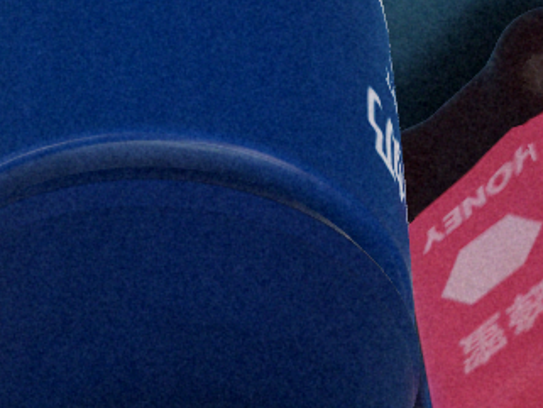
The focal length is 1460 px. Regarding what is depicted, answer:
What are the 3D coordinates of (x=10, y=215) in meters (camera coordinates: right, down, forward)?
(-0.018, 0.001, 0.102)

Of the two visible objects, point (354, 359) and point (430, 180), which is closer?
point (354, 359)

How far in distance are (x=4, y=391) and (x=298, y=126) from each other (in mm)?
33

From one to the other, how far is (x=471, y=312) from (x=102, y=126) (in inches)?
5.38

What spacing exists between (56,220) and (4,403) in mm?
15

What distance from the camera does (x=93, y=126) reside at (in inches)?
4.18

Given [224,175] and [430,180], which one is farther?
[430,180]

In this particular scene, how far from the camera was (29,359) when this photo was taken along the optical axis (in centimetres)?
9.3

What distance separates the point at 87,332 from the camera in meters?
0.094

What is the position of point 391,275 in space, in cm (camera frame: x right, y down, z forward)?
(0.9, 0.6, 11.6)

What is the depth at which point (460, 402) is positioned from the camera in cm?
22.6

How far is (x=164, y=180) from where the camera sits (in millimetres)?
102

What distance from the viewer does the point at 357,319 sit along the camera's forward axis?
4.09 inches

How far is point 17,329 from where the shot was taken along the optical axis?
0.096 meters

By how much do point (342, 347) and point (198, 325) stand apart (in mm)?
11

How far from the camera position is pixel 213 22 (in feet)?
0.380

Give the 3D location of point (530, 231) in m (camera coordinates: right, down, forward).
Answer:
(0.040, 0.004, 0.231)

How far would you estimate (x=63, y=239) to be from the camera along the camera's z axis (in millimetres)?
100

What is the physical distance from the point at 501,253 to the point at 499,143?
23 mm

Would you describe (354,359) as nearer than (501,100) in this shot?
Yes
